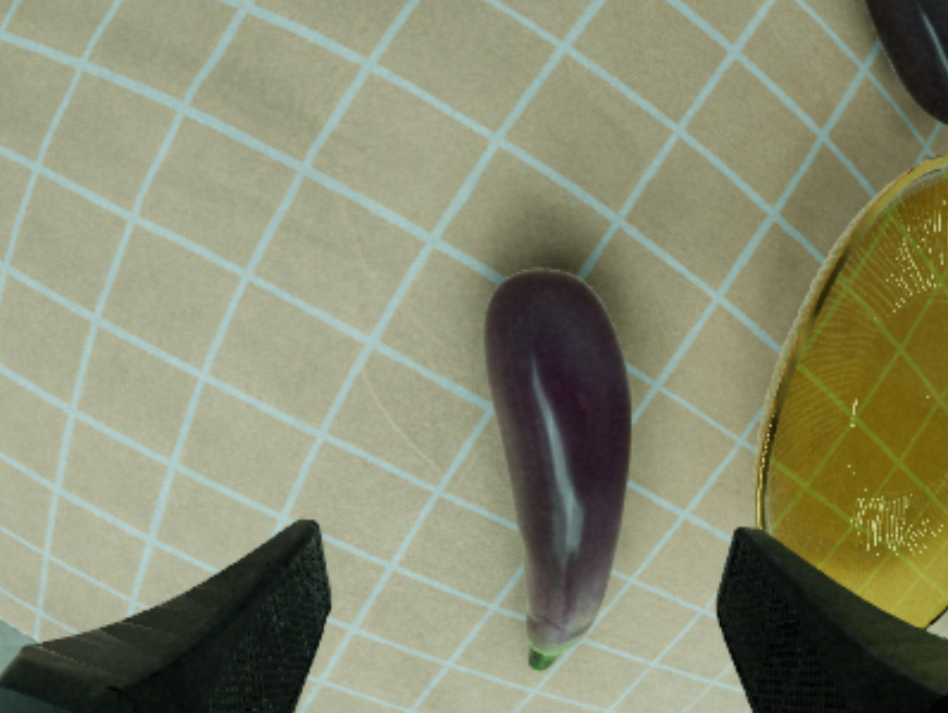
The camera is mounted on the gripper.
Query: What's the tool-frame vertical offset between the gripper's line and the surface at x=165, y=354?
Result: Up 2.9 centimetres.
Query: Does the robot need to move its hand up or down, as its camera sees things, to point at the surface at x=313, y=294?
Result: Up.
Query: How far should the end effector advance along its axis to be level with the surface at x=313, y=294?
Result: 8.2 centimetres.
Query: How much does the wrist need to advance for the fingertips to be even with the amber yellow plate at x=896, y=449?
Result: 12.1 centimetres.
Query: How distant is the purple eggplant at x=579, y=480 from the gripper fingertips?
Result: 5.7 centimetres.
Query: Give me the side offset to the amber yellow plate at x=896, y=449, measured from the fingertips.
Result: Right 18.2 centimetres.
Query: Give me the side offset to the surface at x=313, y=294, measured from the fingertips.
Result: Left 7.0 centimetres.
